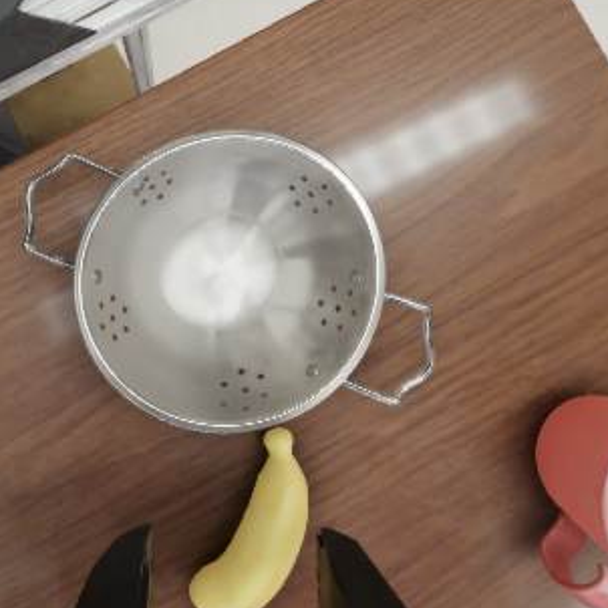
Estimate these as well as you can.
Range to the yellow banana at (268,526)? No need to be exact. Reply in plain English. Judging by eye, the yellow banana at (268,526) is 0.20 meters from the camera.
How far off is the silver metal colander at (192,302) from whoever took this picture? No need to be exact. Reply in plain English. The silver metal colander at (192,302) is at a depth of 0.19 meters.
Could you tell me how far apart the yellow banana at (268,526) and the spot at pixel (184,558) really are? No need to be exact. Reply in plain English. From the yellow banana at (268,526) to the spot at pixel (184,558) it is 0.04 meters.
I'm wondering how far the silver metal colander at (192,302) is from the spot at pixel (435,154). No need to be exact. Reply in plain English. As the crow flies, the spot at pixel (435,154) to the silver metal colander at (192,302) is 0.12 meters.
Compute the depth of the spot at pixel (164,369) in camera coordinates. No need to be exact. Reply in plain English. From the viewpoint of this photo, the spot at pixel (164,369) is 0.18 meters away.
